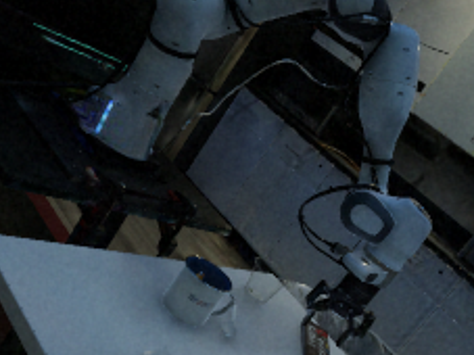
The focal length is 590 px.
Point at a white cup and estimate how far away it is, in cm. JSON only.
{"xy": [193, 295], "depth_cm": 100.2}
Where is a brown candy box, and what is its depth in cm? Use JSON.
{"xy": [318, 341], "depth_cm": 126.6}
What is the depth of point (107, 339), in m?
0.855
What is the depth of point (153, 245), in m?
2.955
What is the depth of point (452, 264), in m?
2.742
